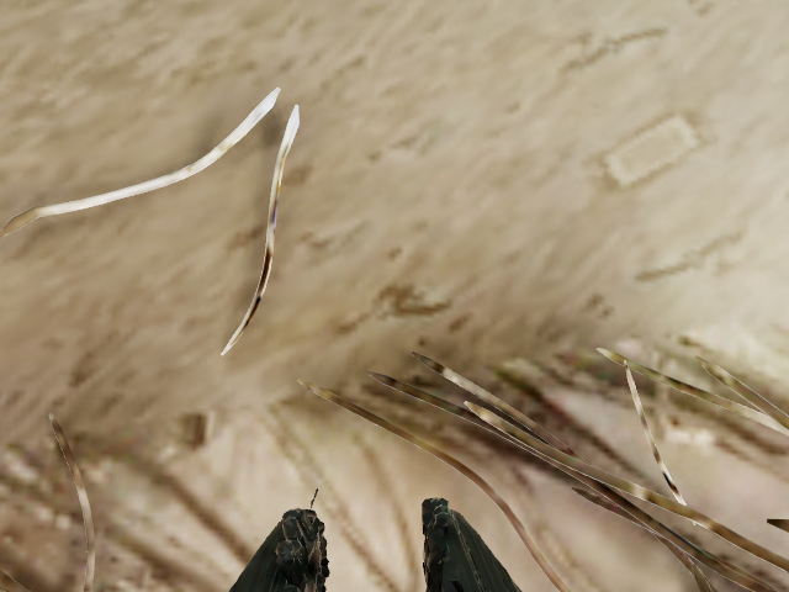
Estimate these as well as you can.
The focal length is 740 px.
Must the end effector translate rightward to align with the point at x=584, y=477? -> yes
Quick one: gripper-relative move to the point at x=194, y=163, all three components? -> left by 0.045 m, up by 0.015 m, forward by 0.122 m
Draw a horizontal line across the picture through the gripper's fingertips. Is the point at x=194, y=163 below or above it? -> above
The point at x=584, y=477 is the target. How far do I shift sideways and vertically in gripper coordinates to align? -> right by 0.052 m, down by 0.048 m
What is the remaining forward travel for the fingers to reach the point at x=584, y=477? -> 0.066 m
